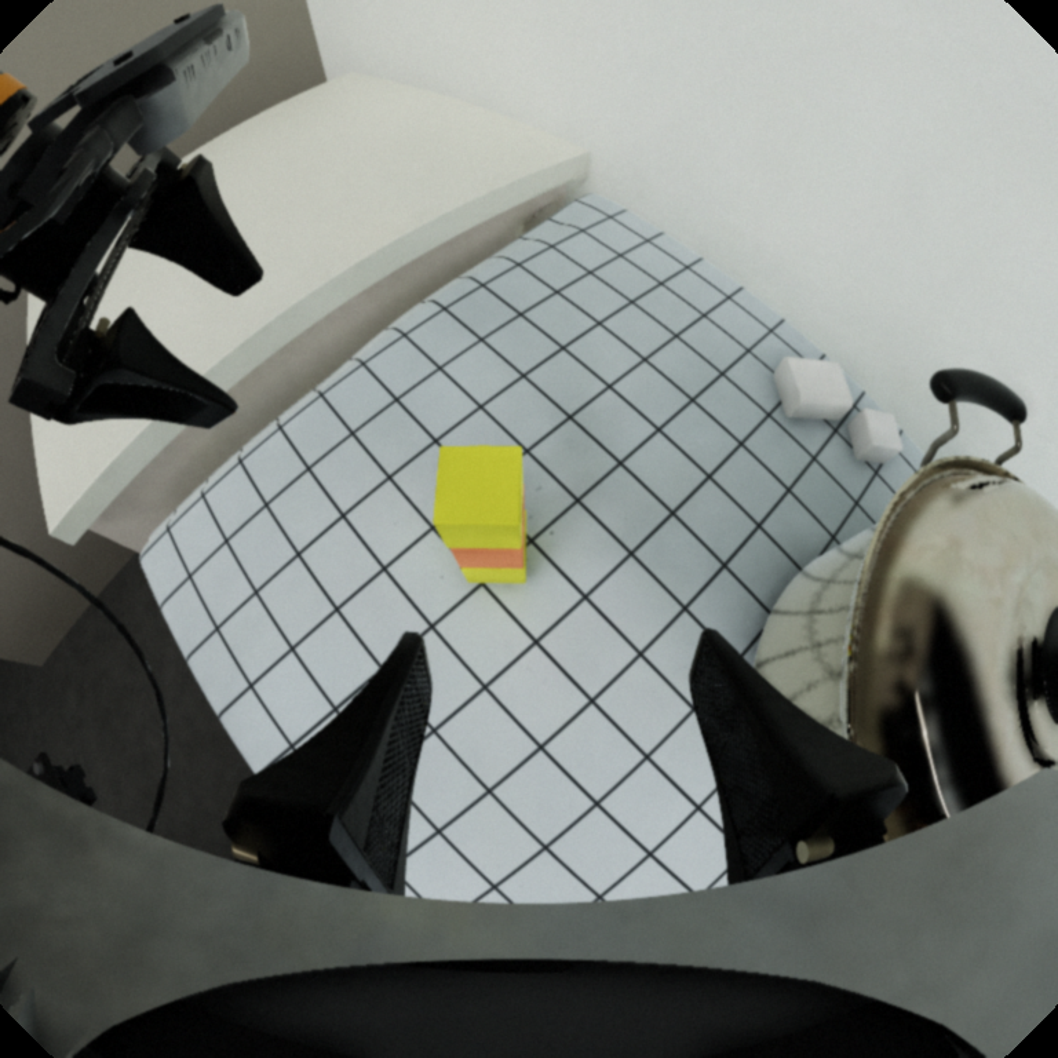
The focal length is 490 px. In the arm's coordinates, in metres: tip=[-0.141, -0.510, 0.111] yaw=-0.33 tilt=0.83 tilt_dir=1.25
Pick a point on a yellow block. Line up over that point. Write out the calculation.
Yellow block: at (488, 491)
Where the gripper would land: (546, 672)
Error right in the picture: about -0.026 m
Error up in the picture: about 0.068 m
Picture right, in the arm's axes = (cos(yaw), sin(yaw)) = (cos(-0.33), sin(-0.33)) = (0.946, -0.324)
Picture up, in the arm's axes = (-sin(yaw), cos(yaw)) = (0.324, 0.946)
Move = error right * picture right + error up * picture up = -0.026 * (0.946, -0.324) + 0.068 * (0.324, 0.946) = (-0.003, 0.073) m
New position = tip + move = (-0.141, -0.510) + (-0.003, 0.073) = (-0.144, -0.437) m
Length of the move = sqrt((-0.003)^2 + 0.073^2) = 0.073 m
Lined up before the move (within 0.02 m)? 0.073 >= 0.02, so no
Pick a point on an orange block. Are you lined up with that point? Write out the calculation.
Orange block: at (466, 559)
Where the gripper would land: (546, 672)
Error right in the picture: about -0.041 m
Error up in the picture: about 0.052 m
Picture right, in the arm's axes = (cos(yaw), sin(yaw)) = (cos(-0.33), sin(-0.33)) = (0.946, -0.324)
Picture up, in the arm's axes = (-sin(yaw), cos(yaw)) = (0.324, 0.946)
Move = error right * picture right + error up * picture up = -0.041 * (0.946, -0.324) + 0.052 * (0.324, 0.946) = (-0.022, 0.062) m
New position = tip + move = (-0.141, -0.510) + (-0.022, 0.062) = (-0.163, -0.448) m
Length of the move = sqrt((-0.022)^2 + 0.062^2) = 0.066 m
Lined up (within 0.02 m)? 0.066 >= 0.02, so no
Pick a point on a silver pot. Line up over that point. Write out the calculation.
Silver pot: at (818, 670)
Where the gripper would land: (546, 672)
Error right in the picture: about 0.118 m
Error up in the picture: about -0.008 m
Picture right, in the arm's axes = (cos(yaw), sin(yaw)) = (cos(-0.33), sin(-0.33)) = (0.946, -0.324)
Picture up, in the arm's axes = (-sin(yaw), cos(yaw)) = (0.324, 0.946)
Move = error right * picture right + error up * picture up = 0.118 * (0.946, -0.324) + (-0.008) * (0.324, 0.946) = (0.109, -0.046) m
New position = tip + move = (-0.141, -0.510) + (0.109, -0.046) = (-0.032, -0.556) m
Length of the move = sqrt(0.109^2 + (-0.046)^2) = 0.118 m
Lined up before the move (within 0.02 m)? 0.118 >= 0.02, so no
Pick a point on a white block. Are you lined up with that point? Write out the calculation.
White block: at (805, 394)
Where the gripper would land: (546, 672)
Error right in the picture: about 0.183 m
Error up in the picture: about 0.177 m
Picture right, in the arm's axes = (cos(yaw), sin(yaw)) = (cos(-0.33), sin(-0.33)) = (0.946, -0.324)
Picture up, in the arm's axes = (-sin(yaw), cos(yaw)) = (0.324, 0.946)
Move = error right * picture right + error up * picture up = 0.183 * (0.946, -0.324) + 0.177 * (0.324, 0.946) = (0.230, 0.108) m
New position = tip + move = (-0.141, -0.510) + (0.230, 0.108) = (0.089, -0.402) m
Length of the move = sqrt(0.230^2 + 0.108^2) = 0.254 m
Lined up (within 0.02 m)? 0.254 >= 0.02, so no
